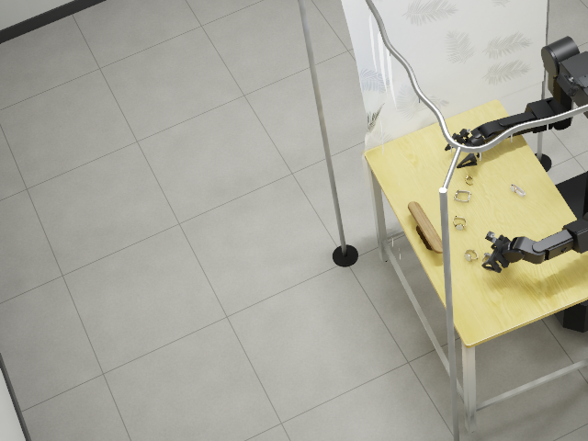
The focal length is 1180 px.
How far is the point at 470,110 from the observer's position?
191.91 inches

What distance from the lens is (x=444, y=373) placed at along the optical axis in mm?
5003

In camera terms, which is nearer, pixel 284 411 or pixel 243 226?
pixel 284 411

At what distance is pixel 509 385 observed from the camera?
4929 millimetres

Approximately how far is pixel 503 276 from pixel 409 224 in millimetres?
426

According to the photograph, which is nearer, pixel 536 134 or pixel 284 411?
pixel 284 411

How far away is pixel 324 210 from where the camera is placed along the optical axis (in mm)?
5601

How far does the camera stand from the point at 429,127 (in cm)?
485.1

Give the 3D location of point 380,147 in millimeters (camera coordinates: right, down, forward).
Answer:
(353, -297, 4822)

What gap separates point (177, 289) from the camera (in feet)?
17.86

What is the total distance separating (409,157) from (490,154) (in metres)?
0.32

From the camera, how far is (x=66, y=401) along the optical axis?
5167 mm

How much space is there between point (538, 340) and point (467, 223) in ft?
2.62

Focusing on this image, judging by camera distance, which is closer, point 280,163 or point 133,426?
point 133,426

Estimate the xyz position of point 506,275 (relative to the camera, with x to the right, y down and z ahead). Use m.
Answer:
(0.786, 0.202, 4.377)

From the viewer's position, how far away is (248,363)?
5160 mm

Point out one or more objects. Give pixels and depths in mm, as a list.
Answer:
- brown wooden watch stand (428, 231): 4452 mm

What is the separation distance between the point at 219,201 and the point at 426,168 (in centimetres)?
134.0
